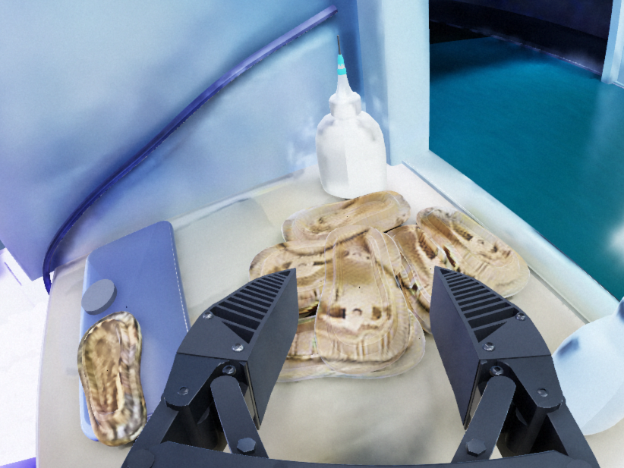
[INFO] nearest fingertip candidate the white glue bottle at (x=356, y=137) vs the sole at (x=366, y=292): sole
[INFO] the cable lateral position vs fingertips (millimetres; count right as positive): -232
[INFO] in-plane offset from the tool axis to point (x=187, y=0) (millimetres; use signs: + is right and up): -116, 154
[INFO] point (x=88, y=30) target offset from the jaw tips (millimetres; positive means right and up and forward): -176, 141, 58
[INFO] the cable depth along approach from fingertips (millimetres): 62
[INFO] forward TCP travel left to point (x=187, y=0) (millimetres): 88
